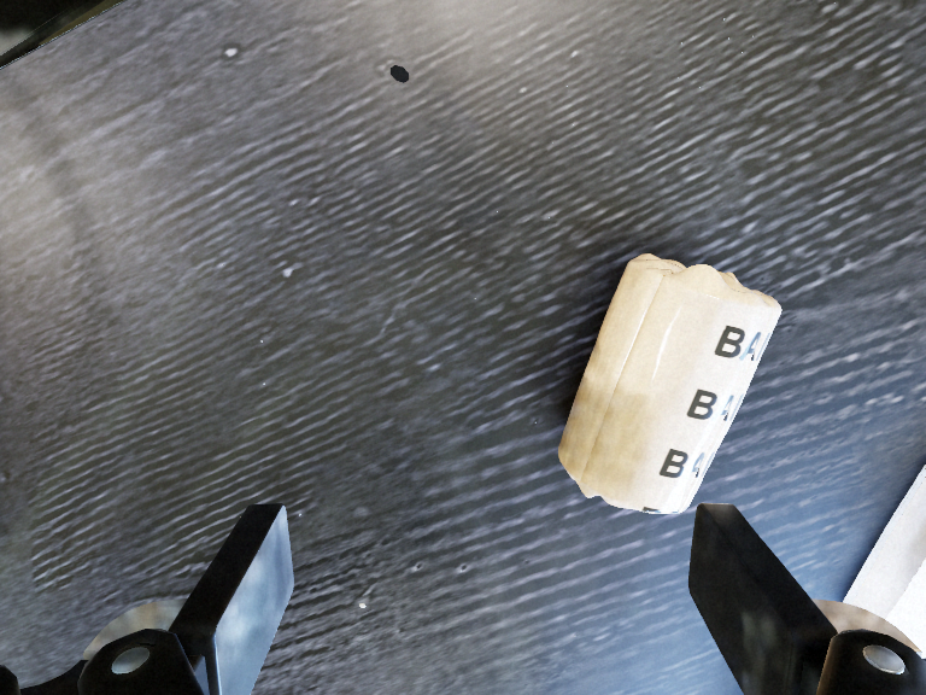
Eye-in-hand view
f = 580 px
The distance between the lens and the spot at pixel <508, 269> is 0.21 m.
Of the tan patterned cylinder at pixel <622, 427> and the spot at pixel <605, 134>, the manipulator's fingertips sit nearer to the tan patterned cylinder.
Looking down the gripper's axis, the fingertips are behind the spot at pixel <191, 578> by 0.09 m.
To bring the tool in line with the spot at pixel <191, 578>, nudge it left.
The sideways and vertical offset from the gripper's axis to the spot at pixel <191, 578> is 0.12 m to the left and 0.09 m down.
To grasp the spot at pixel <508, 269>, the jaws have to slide right.
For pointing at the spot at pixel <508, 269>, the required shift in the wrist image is up.
